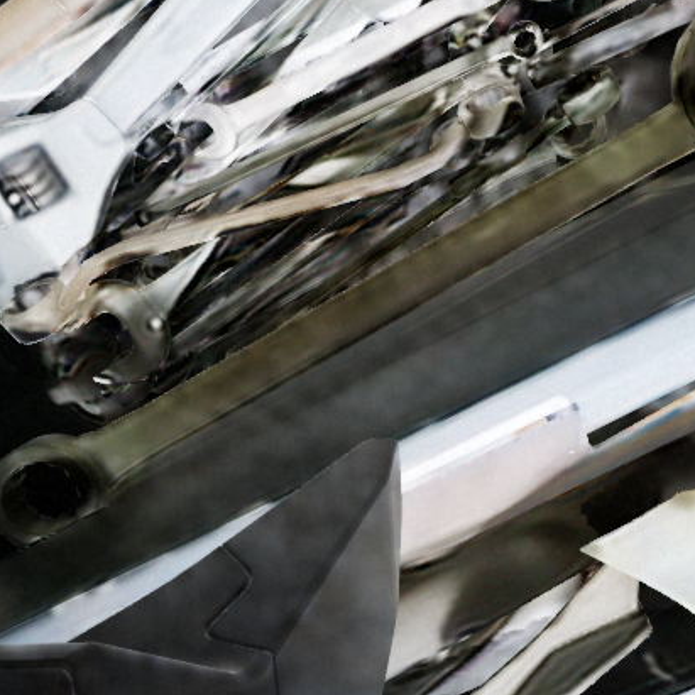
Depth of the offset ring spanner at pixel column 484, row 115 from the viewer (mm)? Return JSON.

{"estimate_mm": 255}

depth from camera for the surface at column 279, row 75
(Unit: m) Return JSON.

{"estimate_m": 0.28}

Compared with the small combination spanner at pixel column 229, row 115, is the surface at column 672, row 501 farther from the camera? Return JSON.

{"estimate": false}

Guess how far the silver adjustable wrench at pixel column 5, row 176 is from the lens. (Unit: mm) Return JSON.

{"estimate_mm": 290}

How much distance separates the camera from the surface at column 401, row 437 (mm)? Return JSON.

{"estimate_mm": 178}

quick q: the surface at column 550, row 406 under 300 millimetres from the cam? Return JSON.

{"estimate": true}

